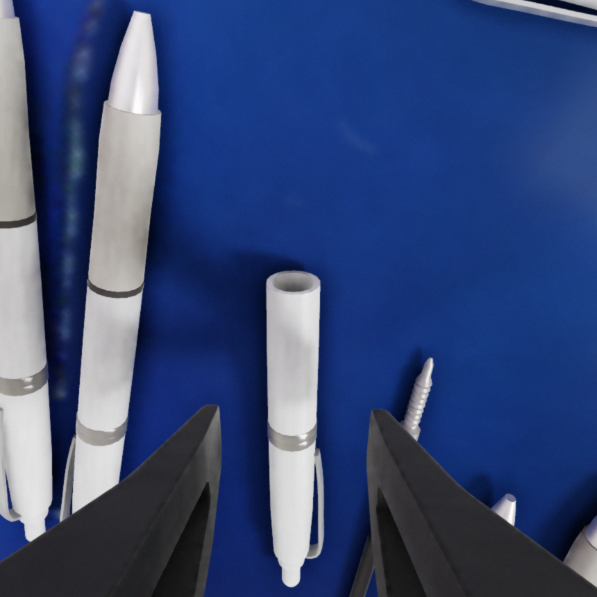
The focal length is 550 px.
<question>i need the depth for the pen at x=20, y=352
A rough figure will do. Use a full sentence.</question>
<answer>Relative to the camera, the pen at x=20, y=352 sits at a depth of 12 centimetres.</answer>
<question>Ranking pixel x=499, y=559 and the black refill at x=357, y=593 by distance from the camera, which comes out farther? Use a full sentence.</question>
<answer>Between pixel x=499, y=559 and the black refill at x=357, y=593, the object deeper in the scene is the black refill at x=357, y=593.</answer>
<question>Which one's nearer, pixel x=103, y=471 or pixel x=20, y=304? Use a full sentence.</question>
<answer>When pixel x=103, y=471 and pixel x=20, y=304 are compared by distance to the camera, the closer is pixel x=20, y=304.</answer>
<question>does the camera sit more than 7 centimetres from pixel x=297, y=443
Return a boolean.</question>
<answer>True</answer>
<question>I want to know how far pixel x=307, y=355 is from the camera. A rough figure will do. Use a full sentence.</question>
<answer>Measured from the camera, pixel x=307, y=355 is 12 centimetres away.</answer>
